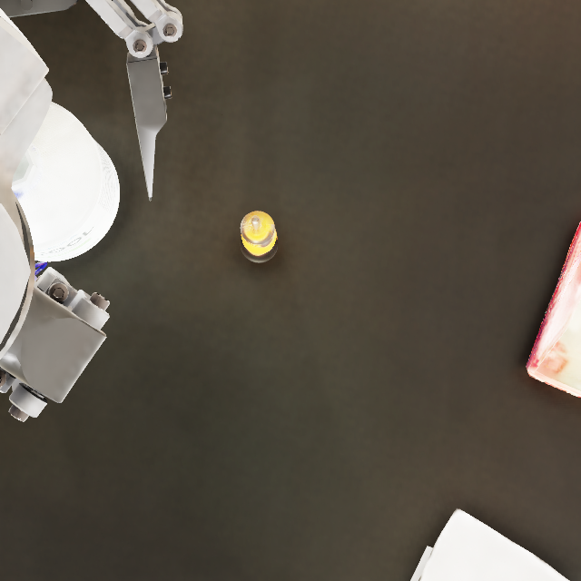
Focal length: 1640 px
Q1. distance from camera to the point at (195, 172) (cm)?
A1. 72.9

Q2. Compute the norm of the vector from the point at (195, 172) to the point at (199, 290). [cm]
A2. 5.2

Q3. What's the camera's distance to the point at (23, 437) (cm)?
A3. 72.4

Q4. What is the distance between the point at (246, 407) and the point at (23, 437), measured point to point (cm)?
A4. 9.9

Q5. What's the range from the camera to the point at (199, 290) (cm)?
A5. 72.7

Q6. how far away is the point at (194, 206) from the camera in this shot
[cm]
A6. 72.9

